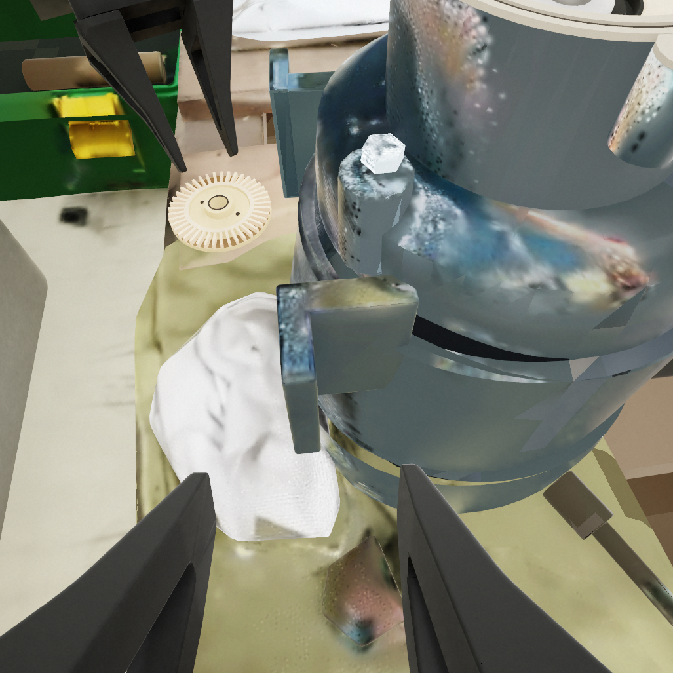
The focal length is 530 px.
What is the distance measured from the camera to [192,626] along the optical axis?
0.284ft

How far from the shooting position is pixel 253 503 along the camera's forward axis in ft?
0.675

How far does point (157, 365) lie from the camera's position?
0.870 ft

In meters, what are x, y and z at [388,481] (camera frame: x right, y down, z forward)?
(0.019, 0.053, 0.196)

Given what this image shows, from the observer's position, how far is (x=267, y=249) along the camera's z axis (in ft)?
0.986

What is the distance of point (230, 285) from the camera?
0.287 m

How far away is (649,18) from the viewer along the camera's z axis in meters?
0.084

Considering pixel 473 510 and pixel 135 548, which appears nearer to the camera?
pixel 135 548

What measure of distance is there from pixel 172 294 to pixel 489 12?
9.17 inches

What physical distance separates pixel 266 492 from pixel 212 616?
5.1cm

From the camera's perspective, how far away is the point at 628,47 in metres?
0.084

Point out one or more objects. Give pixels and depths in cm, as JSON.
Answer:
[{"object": "cream impeller", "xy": [238, 229], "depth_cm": 30.0}]

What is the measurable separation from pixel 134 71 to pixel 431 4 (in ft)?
0.660

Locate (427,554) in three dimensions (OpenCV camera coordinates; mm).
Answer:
(12, 28, 68)

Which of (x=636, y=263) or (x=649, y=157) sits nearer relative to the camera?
(x=649, y=157)

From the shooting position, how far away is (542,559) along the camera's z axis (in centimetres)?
21.2

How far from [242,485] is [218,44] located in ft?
0.690

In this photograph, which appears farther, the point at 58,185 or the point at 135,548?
the point at 58,185
